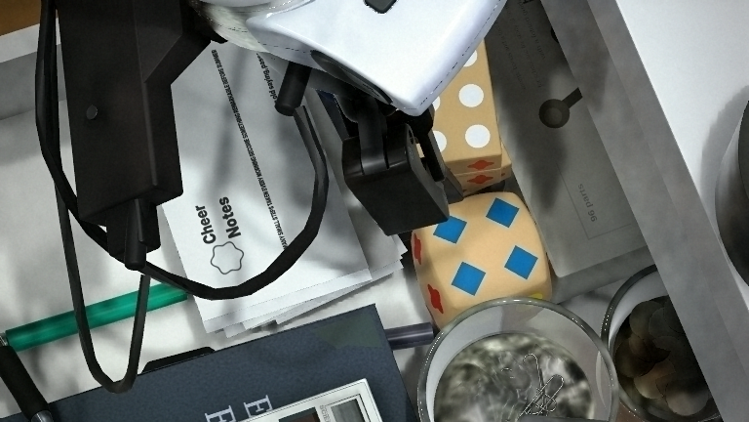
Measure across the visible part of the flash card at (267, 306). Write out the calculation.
True size ~ 7.7 cm
Edge pixels: (204, 327), (370, 274)
Apparent size = sqrt((370 - 204)**2 + (327 - 274)**2) = 174 px
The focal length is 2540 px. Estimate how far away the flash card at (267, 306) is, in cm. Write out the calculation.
Depth = focal length * true size / apparent size = 2540 * 7.7 / 174 = 112.4 cm
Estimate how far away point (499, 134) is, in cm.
114.1
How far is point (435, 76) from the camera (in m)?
0.884
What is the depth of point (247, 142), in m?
1.135
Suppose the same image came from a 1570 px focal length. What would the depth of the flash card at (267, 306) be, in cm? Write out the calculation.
Depth = focal length * true size / apparent size = 1570 * 7.7 / 174 = 69.5 cm
